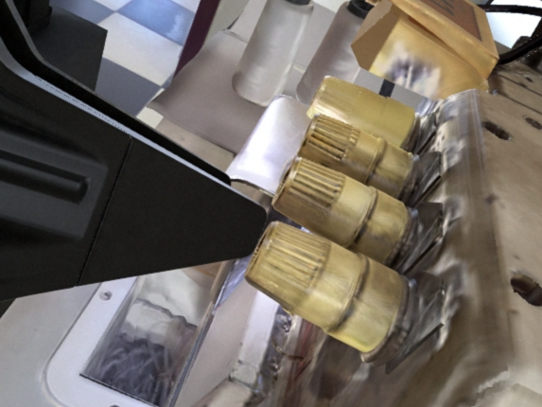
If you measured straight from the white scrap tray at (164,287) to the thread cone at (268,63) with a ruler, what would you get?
23.7 cm
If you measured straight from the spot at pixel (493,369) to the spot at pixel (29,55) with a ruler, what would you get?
12.0 cm
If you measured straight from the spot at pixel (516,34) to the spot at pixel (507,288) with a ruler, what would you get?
120.6 cm
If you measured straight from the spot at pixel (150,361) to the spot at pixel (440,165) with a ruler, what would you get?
25.9 cm
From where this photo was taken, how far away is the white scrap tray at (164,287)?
38.6 cm
